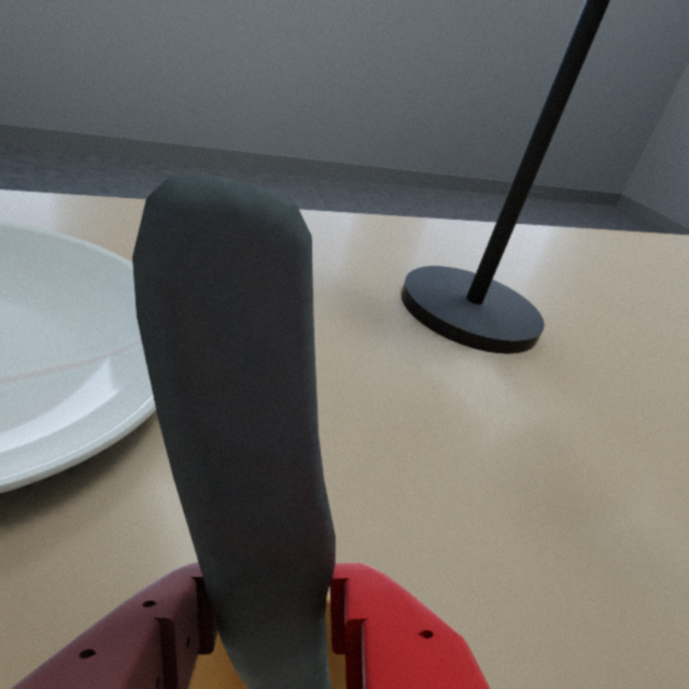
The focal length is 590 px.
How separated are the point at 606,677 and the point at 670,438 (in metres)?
0.18

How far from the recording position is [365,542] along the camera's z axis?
22.4 centimetres

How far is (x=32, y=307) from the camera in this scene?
0.29m

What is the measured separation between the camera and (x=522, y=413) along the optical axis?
324 millimetres

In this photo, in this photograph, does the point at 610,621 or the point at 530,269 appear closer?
the point at 610,621

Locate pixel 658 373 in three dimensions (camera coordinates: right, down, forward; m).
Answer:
(0.216, 0.020, 0.409)

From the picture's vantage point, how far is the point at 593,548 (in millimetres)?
251

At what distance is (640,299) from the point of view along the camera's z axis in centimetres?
52.3

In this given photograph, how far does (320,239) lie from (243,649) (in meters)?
0.39

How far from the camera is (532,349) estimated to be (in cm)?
39.2

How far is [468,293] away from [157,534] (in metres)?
0.27

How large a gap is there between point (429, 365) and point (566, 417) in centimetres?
8.2

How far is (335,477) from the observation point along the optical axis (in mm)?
249

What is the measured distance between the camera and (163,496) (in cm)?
21.9

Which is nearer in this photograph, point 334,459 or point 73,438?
point 73,438

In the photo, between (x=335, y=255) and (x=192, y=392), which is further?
(x=335, y=255)

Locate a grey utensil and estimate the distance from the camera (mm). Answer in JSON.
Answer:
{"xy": [207, 318], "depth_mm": 50}

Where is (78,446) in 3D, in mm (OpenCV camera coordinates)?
(-91, 35, 203)
